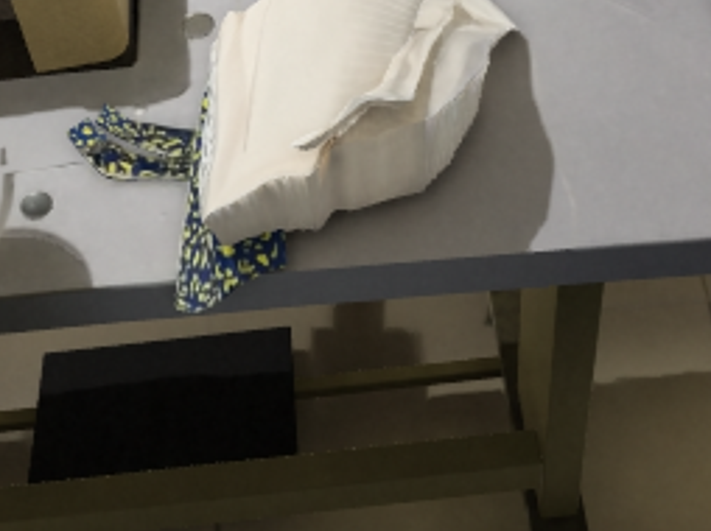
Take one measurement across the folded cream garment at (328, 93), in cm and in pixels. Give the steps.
Actual size ≈ 22.2 cm
Edges: (201, 131), (498, 43)
Apparent size = √((498 - 201)² + (131 - 43)²) = 310 px
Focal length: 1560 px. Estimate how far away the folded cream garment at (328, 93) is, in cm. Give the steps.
Distance from the camera = focal length × actual size / apparent size = 1560 × 22.2 / 310 = 111.7 cm
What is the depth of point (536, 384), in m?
1.550
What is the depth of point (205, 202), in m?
1.060
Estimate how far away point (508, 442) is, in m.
1.571
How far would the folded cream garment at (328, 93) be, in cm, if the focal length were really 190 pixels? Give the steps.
Distance from the camera = focal length × actual size / apparent size = 190 × 22.2 / 310 = 13.6 cm
